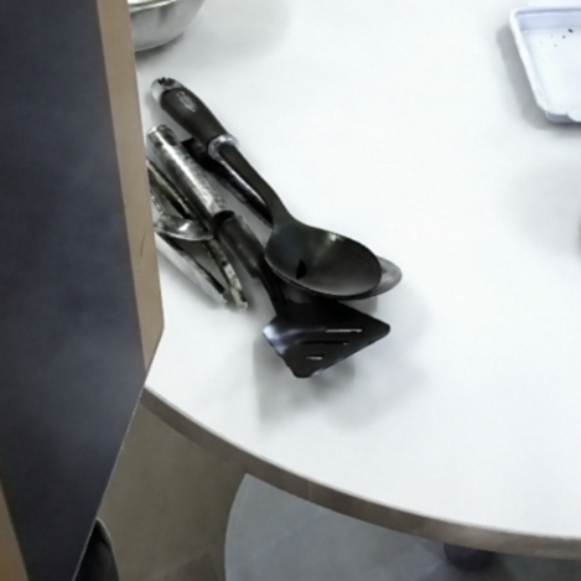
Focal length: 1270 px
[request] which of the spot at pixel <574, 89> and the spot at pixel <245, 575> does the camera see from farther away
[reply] spot at pixel <245, 575>
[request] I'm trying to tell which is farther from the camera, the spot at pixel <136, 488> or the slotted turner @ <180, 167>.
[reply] spot at pixel <136, 488>
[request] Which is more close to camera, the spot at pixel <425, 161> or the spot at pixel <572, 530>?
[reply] spot at pixel <572, 530>
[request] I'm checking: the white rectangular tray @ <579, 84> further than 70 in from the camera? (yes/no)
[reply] No
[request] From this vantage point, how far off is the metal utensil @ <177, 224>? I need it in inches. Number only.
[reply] 38.4
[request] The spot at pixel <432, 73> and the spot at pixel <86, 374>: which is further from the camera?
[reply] spot at pixel <432, 73>
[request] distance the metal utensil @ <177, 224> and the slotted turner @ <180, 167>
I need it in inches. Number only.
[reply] 2.0
